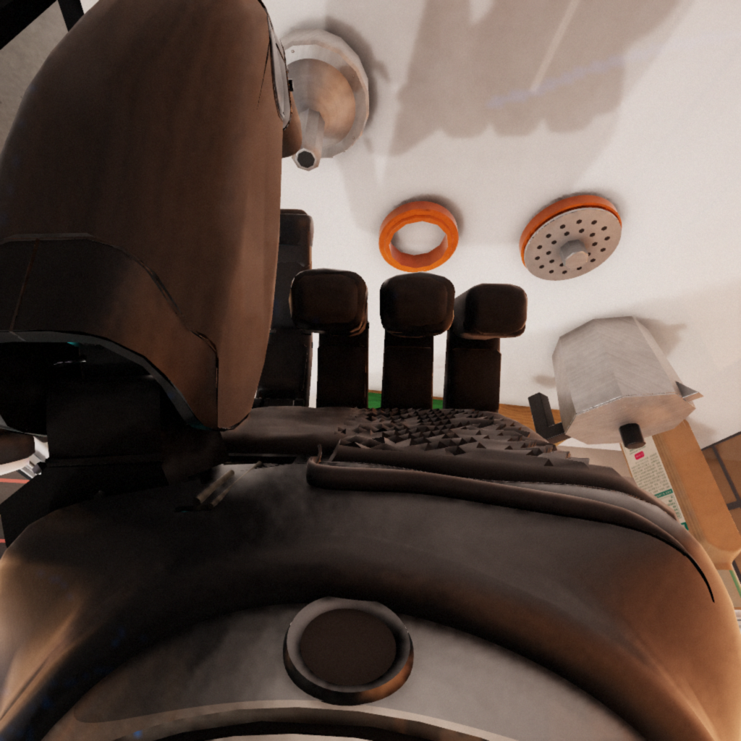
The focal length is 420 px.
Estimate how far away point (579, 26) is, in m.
0.16
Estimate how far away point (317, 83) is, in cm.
16.0
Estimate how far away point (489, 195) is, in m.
0.22
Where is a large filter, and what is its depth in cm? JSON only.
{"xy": [547, 257], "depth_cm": 23.9}
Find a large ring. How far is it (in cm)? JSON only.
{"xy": [584, 200], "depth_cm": 21.6}
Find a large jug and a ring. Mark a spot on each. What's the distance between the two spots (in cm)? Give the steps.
Large jug: at (596, 367), depth ≈ 28.6 cm
Ring: at (415, 214), depth ≈ 22.0 cm
Offset across the image ≈ 15.3 cm
Depth offset = 28.6 - 22.0 = 6.6 cm
Straight-line distance = √(offset across the image² + depth offset²) = √(15.3² + 6.6²) = 16.7 cm
